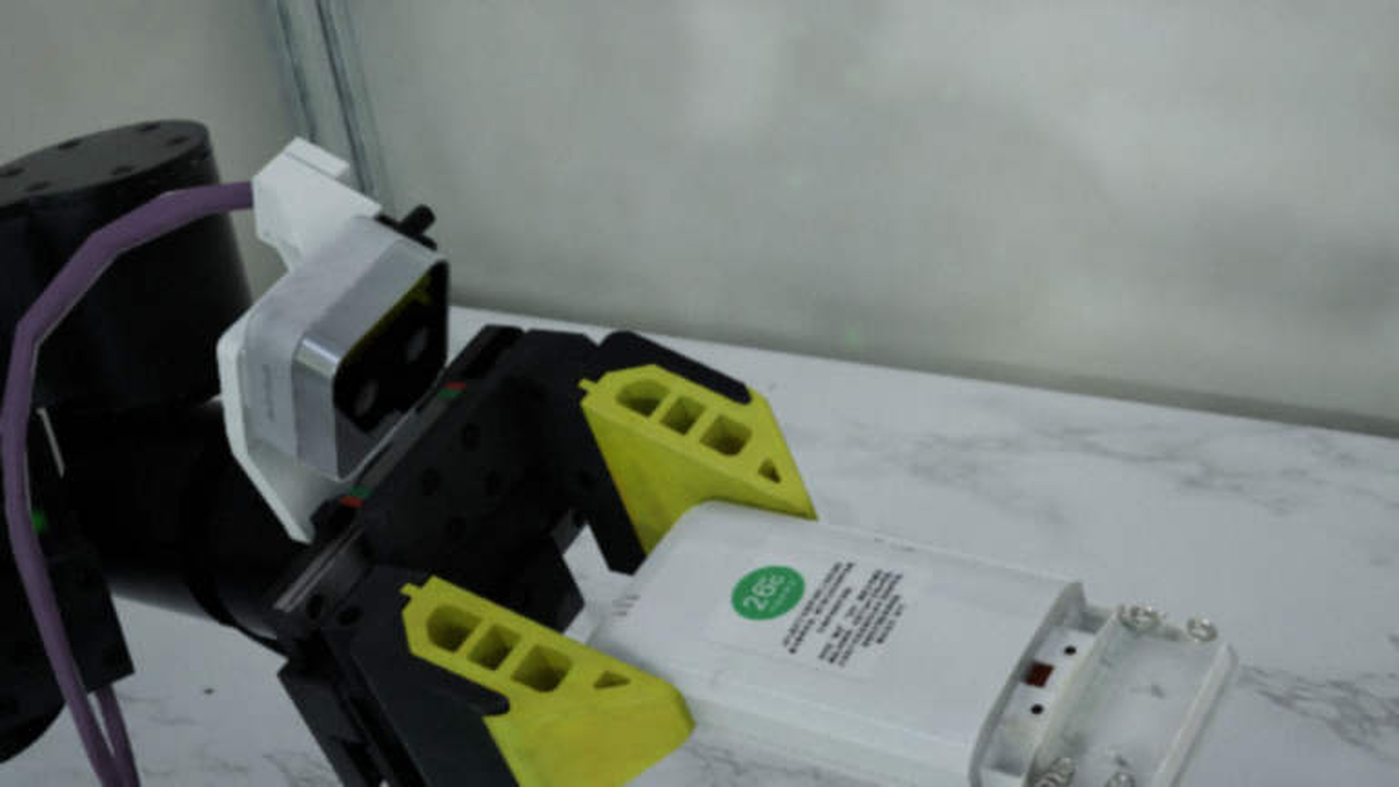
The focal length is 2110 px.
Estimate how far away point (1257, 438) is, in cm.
79.6
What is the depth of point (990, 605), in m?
0.42
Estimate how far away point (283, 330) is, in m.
0.43
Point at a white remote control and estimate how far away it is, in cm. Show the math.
Position in the image: (991, 640)
Opposite edges: (616, 600), (1211, 734)
Size in the image = sqrt((1211 - 616)^2 + (734 - 600)^2) = 610 px
Physical size ≈ 12.8 cm
Depth = focal length * physical size / size in the image = 2110 * 12.8 / 610 = 44.3 cm
